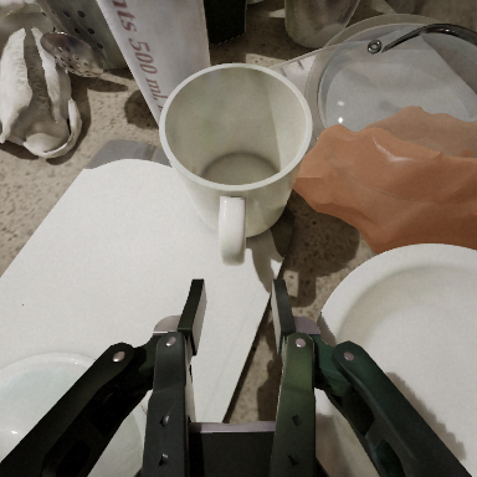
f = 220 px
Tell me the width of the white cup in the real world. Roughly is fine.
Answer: roughly 0.09 m
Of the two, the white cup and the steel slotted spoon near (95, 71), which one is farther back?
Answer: the steel slotted spoon
